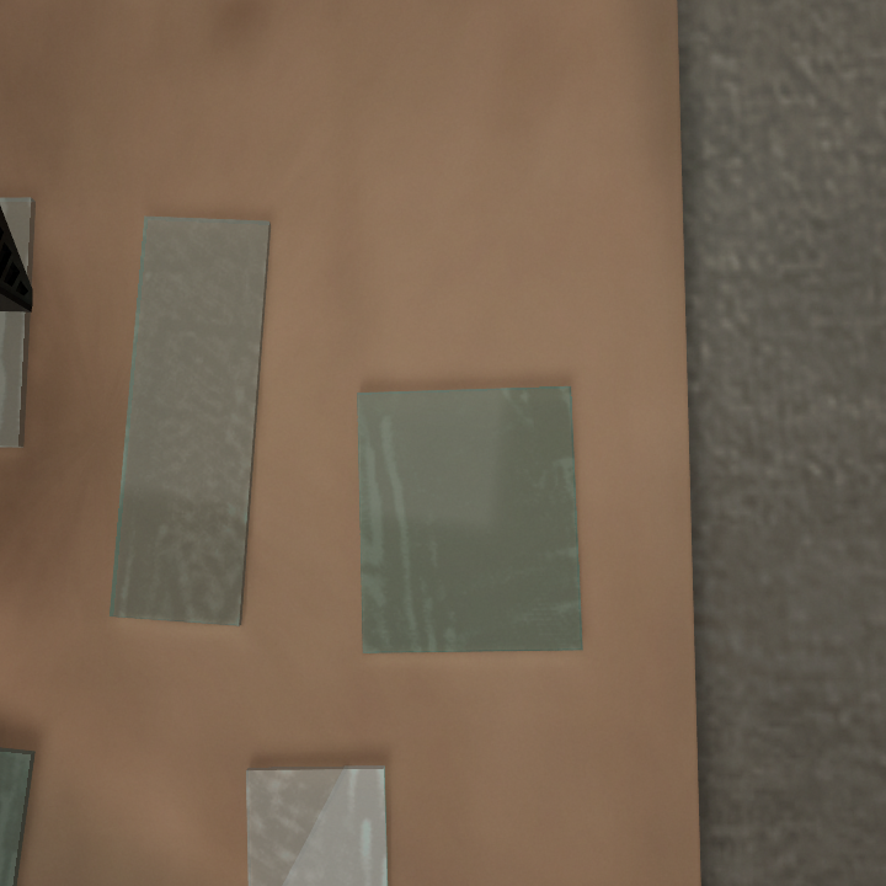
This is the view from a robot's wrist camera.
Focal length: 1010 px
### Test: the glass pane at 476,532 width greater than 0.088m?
No.

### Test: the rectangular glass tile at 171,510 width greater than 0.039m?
No.

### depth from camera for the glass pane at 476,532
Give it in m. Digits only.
0.206

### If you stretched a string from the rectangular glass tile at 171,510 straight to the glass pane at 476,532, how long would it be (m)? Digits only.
0.063

